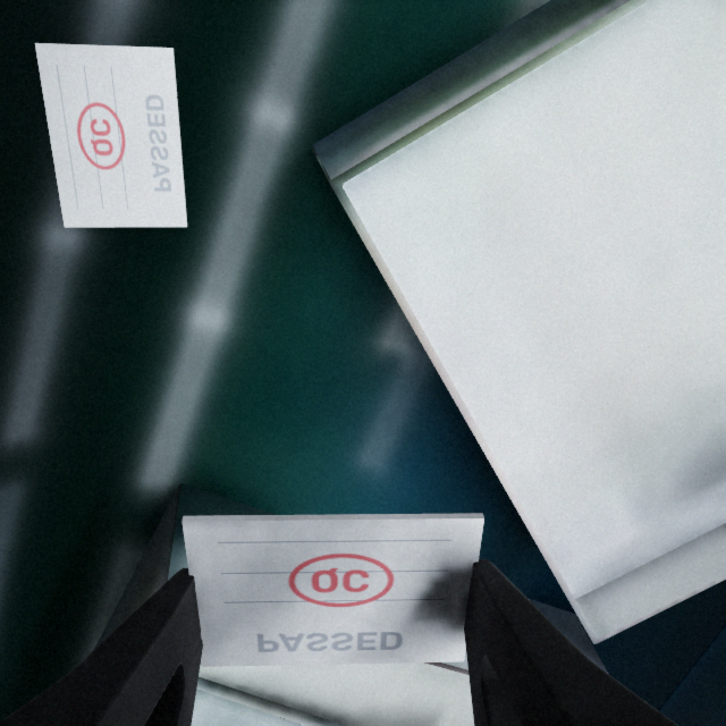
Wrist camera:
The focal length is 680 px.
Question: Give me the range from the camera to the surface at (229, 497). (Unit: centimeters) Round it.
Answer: I'd estimate 24cm.

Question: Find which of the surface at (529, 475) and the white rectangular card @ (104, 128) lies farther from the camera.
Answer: The surface at (529, 475) is the more distant one.

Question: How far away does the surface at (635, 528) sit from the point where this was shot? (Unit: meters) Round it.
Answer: About 0.23m.

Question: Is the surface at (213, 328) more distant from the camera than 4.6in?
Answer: Yes.

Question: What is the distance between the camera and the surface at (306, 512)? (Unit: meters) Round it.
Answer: 0.24m or so.

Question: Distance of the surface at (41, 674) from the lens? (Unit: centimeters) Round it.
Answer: 26cm, roughly.

